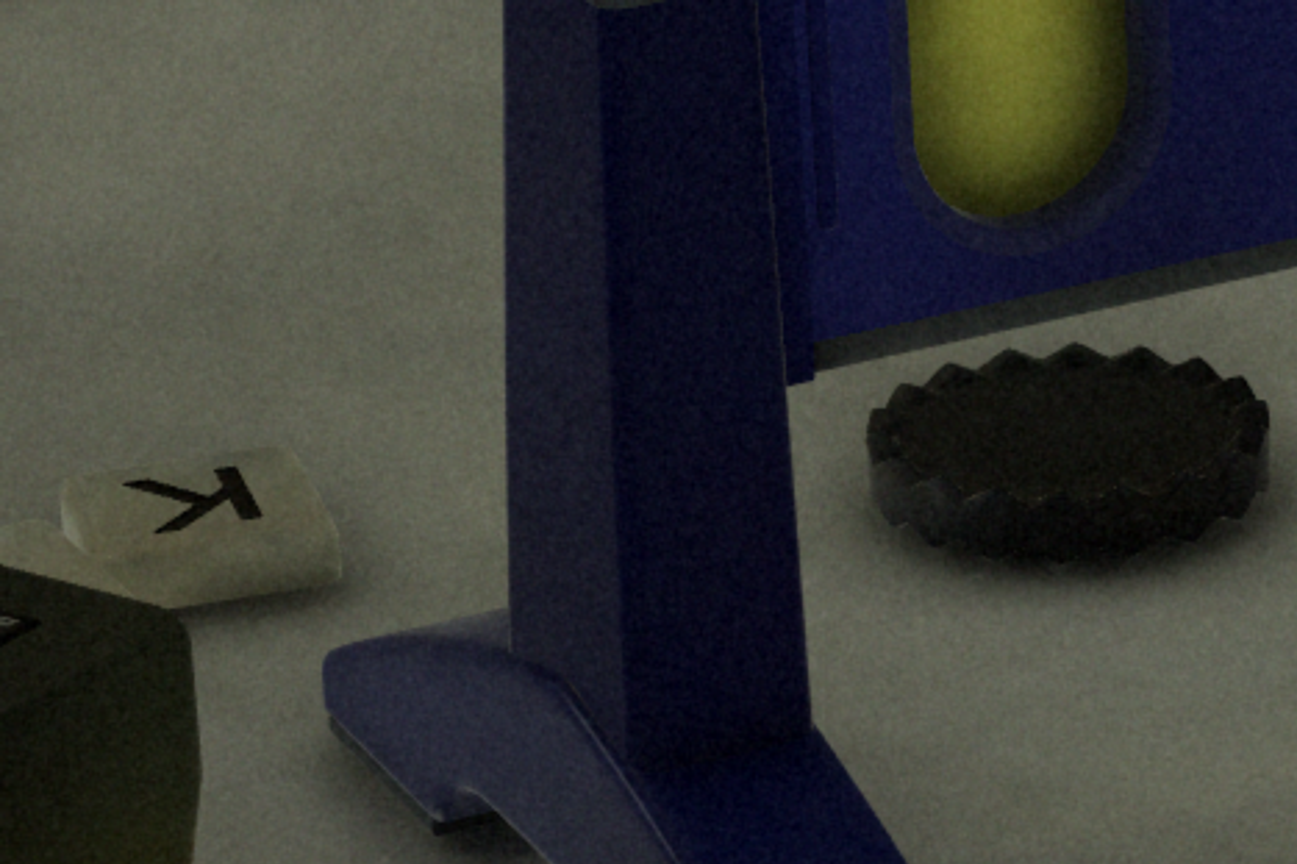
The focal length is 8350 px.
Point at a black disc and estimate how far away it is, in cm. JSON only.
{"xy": [978, 473], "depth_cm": 66.4}
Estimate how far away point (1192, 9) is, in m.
0.576
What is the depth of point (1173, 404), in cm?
67.5
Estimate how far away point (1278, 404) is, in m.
0.687
